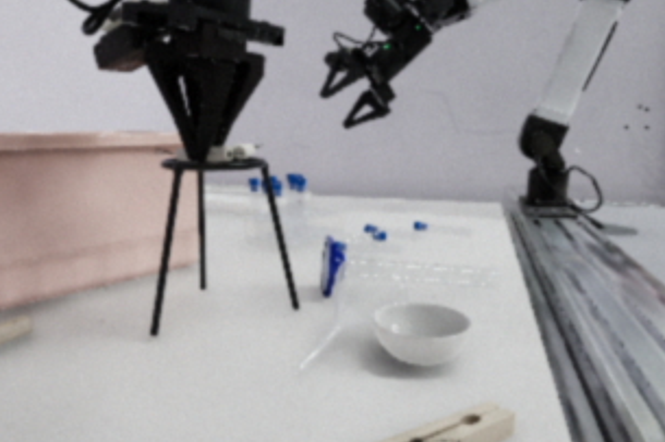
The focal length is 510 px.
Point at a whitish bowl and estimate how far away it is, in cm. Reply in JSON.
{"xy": [432, 323], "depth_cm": 36.7}
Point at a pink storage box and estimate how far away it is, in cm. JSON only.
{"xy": [73, 190], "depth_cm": 44.4}
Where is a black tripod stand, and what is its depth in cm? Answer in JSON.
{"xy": [179, 168], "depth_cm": 36.8}
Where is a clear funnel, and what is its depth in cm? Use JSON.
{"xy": [356, 299], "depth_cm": 36.1}
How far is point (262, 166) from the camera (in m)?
0.395
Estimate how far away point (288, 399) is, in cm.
29.3
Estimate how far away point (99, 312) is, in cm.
42.9
